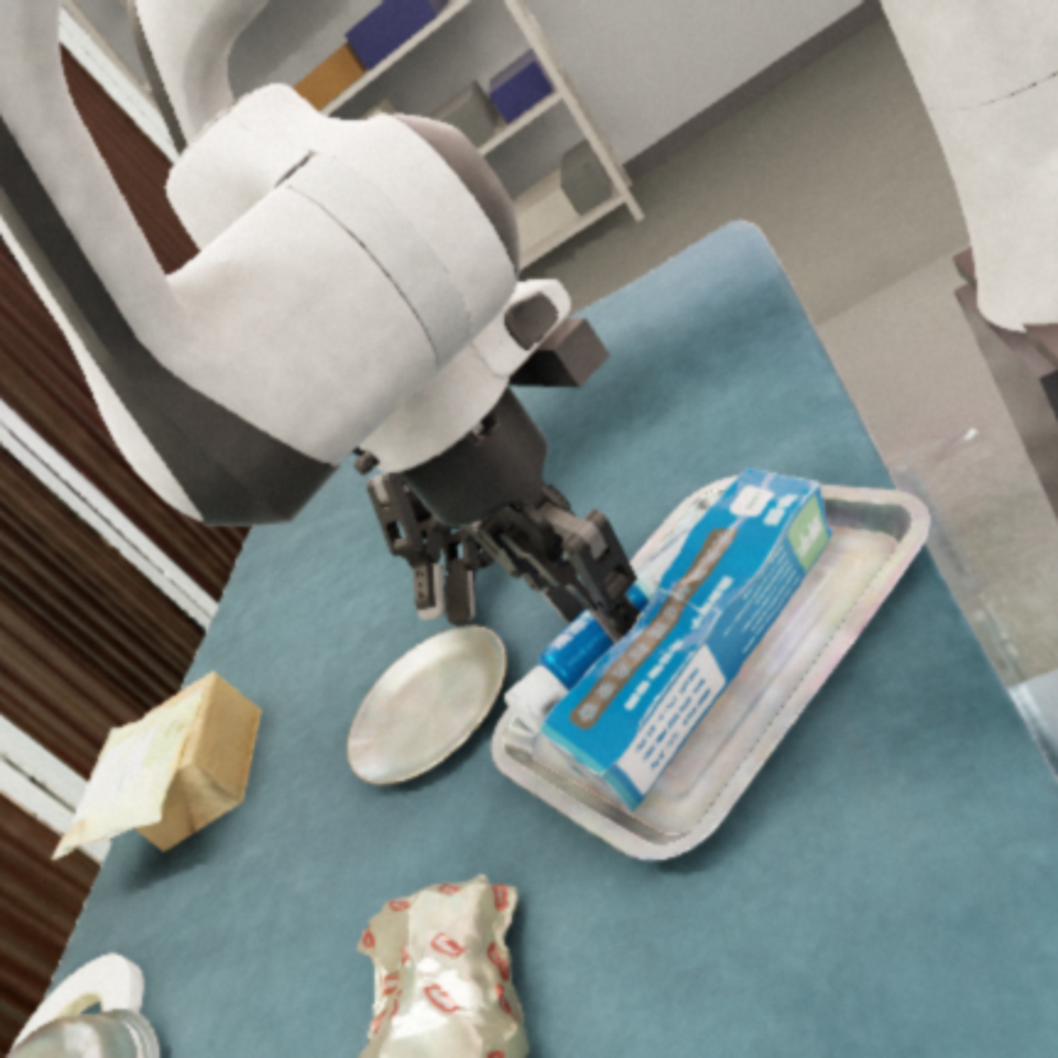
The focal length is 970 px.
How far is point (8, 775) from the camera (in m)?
0.88
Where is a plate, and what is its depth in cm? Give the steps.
Location: (424, 711)
Opposite edges: (355, 775), (497, 634)
Size in pixels = sqrt((497 - 355)**2 + (775 - 634)**2) = 200 px
Physical size ~ 13.8 cm
Distance from the camera = focal length * physical size / size in pixels = 970 * 13.8 / 200 = 66.9 cm
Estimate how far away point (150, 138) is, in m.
1.57
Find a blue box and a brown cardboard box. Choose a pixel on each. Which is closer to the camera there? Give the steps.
Blue box: at (723, 559), depth ~ 53.1 cm
Brown cardboard box: at (236, 718), depth ~ 80.4 cm
Comparison: 53.1 < 80.4
Closer to the camera: blue box
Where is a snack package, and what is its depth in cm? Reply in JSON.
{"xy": [476, 1007], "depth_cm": 43.1}
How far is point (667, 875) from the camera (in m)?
0.46
